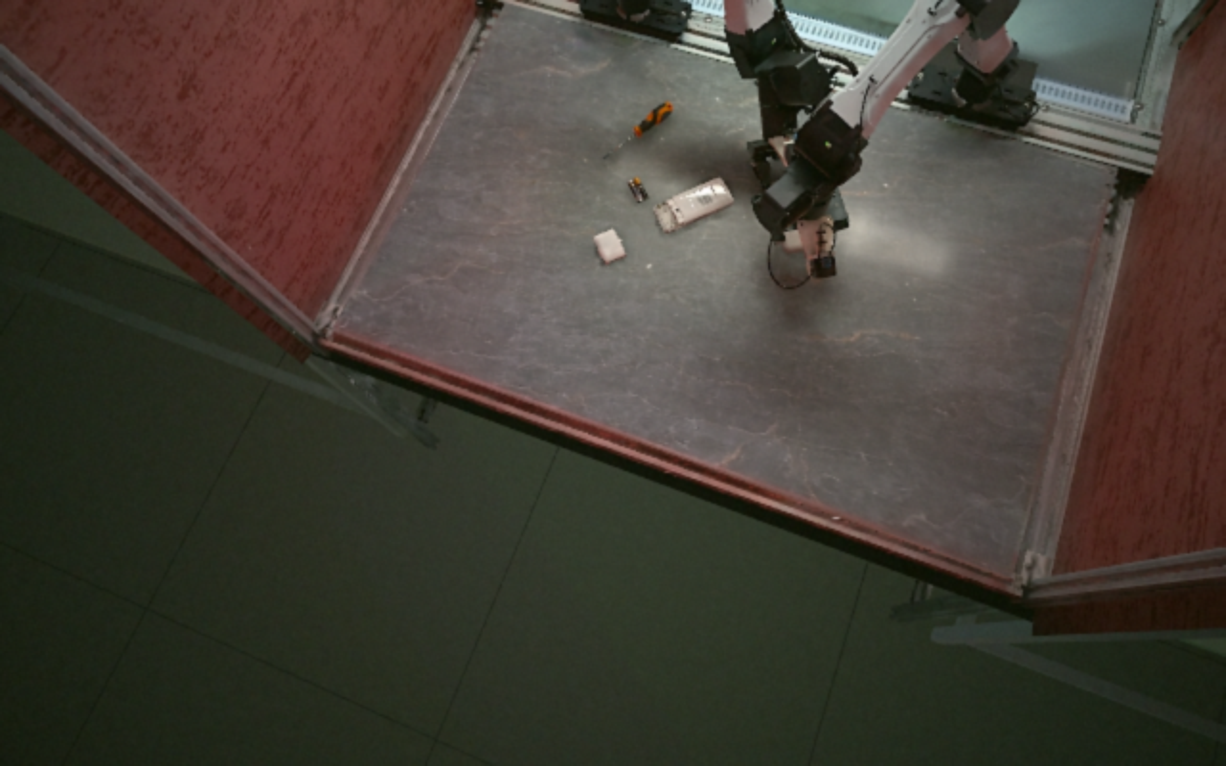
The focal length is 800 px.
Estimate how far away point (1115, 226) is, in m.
1.346
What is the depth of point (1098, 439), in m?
1.174
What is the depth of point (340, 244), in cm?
137.8
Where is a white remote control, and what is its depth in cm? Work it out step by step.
Pixel: (709, 202)
Edge pixels: (659, 220), (727, 190)
Size in the image = sqrt((727 - 659)^2 + (220 - 190)^2) = 74 px
Real size ≈ 12.5 cm
Distance = focal length * real size / size in the image = 800 * 12.5 / 74 = 135.1 cm
